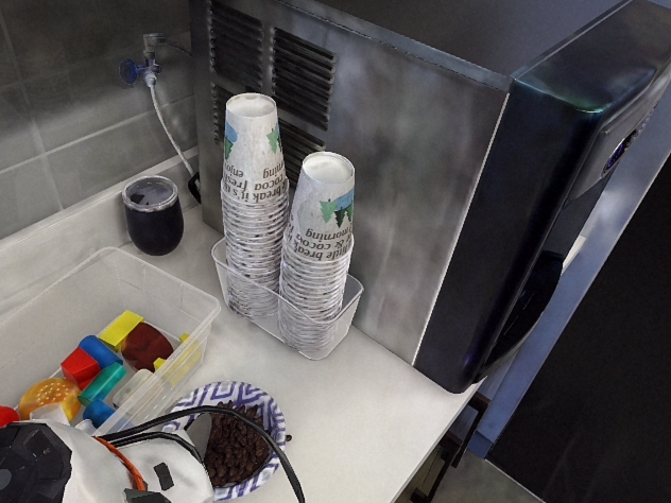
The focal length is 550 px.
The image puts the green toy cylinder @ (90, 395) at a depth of 69.5 cm.
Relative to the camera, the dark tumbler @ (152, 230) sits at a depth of 85.9 cm.
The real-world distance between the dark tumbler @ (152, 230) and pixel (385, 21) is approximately 48.7 cm.
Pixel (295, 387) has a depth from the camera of 76.3 cm.
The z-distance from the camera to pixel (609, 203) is 99.7 cm.
